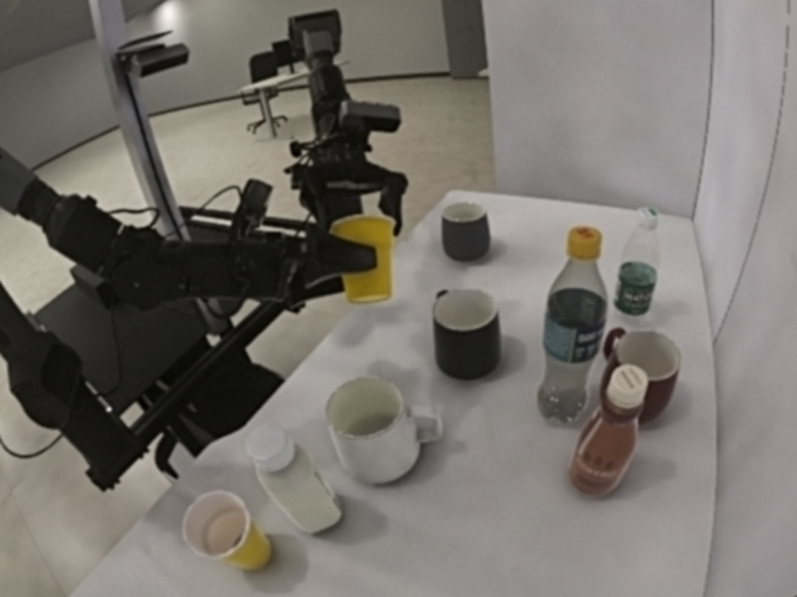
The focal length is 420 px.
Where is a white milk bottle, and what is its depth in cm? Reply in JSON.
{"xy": [272, 442], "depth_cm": 30.2}
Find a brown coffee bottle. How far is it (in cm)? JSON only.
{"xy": [614, 445], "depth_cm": 30.2}
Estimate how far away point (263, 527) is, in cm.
36.1
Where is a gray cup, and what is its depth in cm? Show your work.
Pixel: (456, 224)
Opposite edges: (442, 231), (489, 231)
Size in pixels = 489 − 442 = 47 px
True size ≈ 8.5 cm
Depth = focal length × true size ÷ size in pixels = 420 × 8.5 ÷ 47 = 76.0 cm
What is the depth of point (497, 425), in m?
0.454
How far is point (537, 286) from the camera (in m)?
0.671
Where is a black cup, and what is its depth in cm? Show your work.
Pixel: (458, 321)
Opposite edges: (467, 288), (467, 380)
Size in pixels = 380 − 288 = 92 px
True size ≈ 12.1 cm
Depth = focal length × true size ÷ size in pixels = 420 × 12.1 ÷ 92 = 55.2 cm
